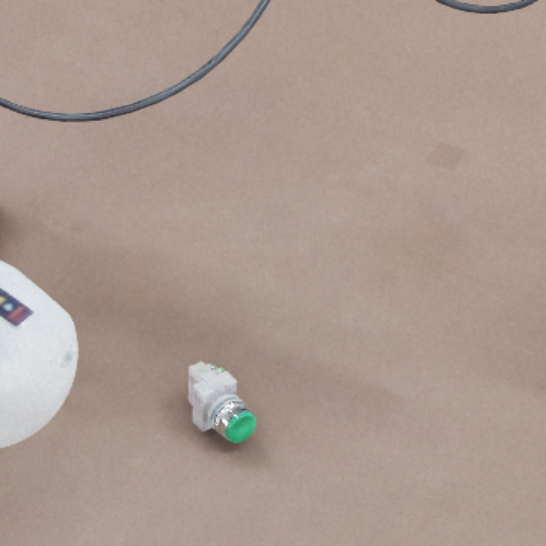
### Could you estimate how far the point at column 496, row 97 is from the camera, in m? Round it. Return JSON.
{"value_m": 3.1}

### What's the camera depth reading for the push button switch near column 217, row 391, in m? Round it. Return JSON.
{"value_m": 2.7}

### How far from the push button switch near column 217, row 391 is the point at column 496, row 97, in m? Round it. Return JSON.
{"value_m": 0.5}

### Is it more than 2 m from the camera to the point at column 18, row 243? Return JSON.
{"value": true}

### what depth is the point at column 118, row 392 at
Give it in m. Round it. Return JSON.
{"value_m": 2.8}

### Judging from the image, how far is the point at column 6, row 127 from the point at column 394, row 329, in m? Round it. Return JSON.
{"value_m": 0.4}

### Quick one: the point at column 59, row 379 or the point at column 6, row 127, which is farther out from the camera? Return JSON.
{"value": "point at column 6, row 127"}

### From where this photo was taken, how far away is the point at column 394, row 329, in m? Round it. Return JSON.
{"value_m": 2.9}

